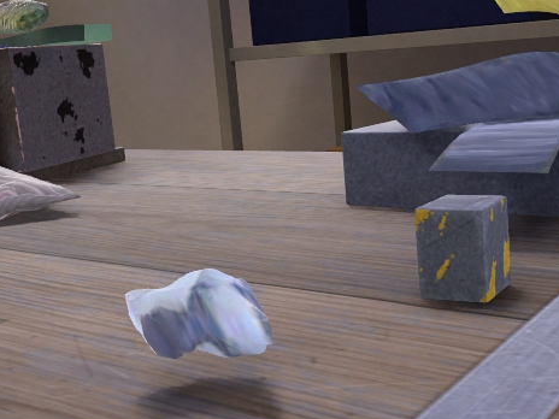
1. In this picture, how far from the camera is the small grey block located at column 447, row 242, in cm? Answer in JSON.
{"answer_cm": 18.0}
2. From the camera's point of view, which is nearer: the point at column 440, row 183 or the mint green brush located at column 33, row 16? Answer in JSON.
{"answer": "point at column 440, row 183"}
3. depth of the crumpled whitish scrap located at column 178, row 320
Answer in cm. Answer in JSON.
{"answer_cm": 14.1}
